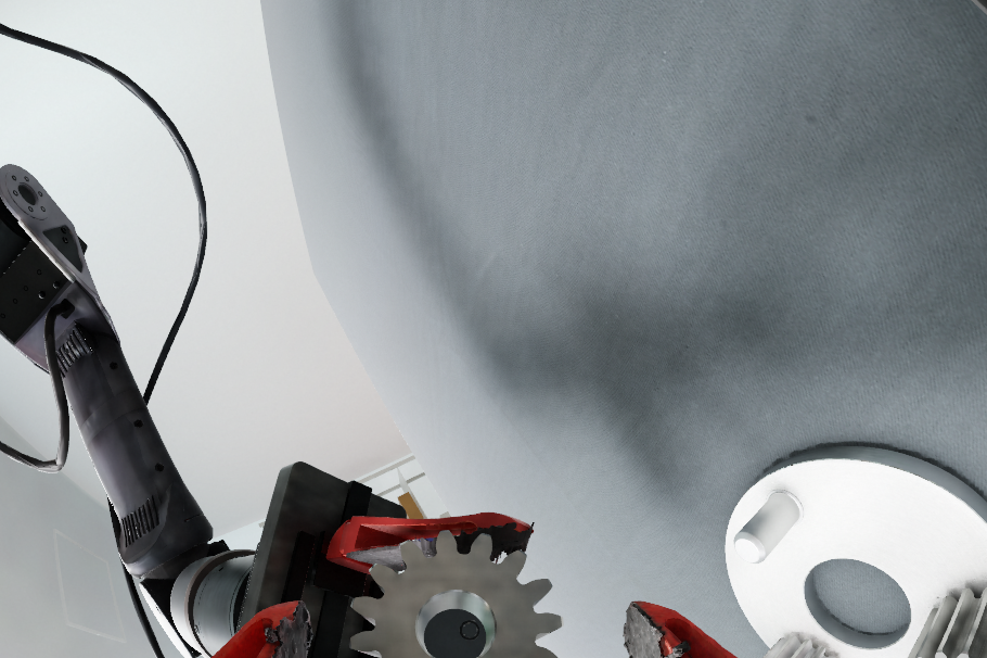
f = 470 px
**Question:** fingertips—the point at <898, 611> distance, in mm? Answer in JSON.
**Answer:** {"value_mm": 165}

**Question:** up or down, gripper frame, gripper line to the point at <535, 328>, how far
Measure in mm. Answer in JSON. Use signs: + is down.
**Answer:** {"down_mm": -58}

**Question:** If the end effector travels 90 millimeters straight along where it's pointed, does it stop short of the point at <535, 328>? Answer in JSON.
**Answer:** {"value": true}

